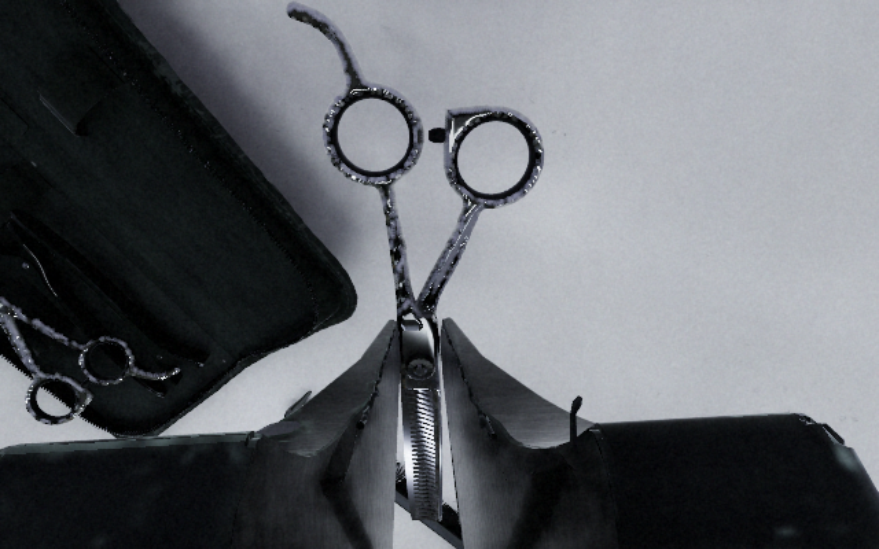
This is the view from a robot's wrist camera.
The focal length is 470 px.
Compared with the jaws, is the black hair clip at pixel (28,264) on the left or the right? left
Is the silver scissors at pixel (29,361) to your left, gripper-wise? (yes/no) yes
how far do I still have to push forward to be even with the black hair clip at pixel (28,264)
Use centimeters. 8.1 centimeters
